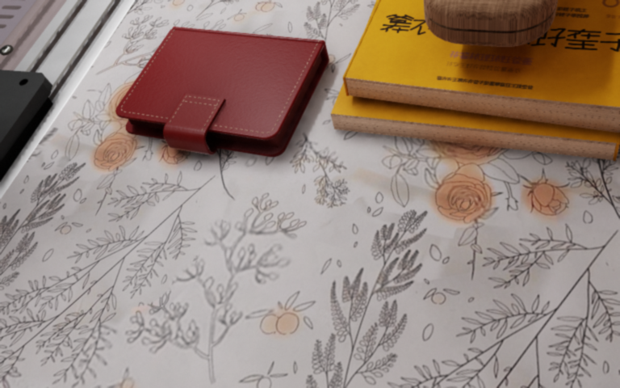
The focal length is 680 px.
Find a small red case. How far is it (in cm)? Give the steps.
Location: (232, 111)
Endpoints: (131, 85), (308, 101)
Span in the image = √((308 − 131)² + (101 − 85)²) = 178 px
Real span ≈ 10.8 cm
Distance = focal length × real span / span in the image = 680 × 10.8 / 178 = 41.3 cm
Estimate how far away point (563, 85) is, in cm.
32.1
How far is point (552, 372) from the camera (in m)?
0.27
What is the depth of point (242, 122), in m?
0.37
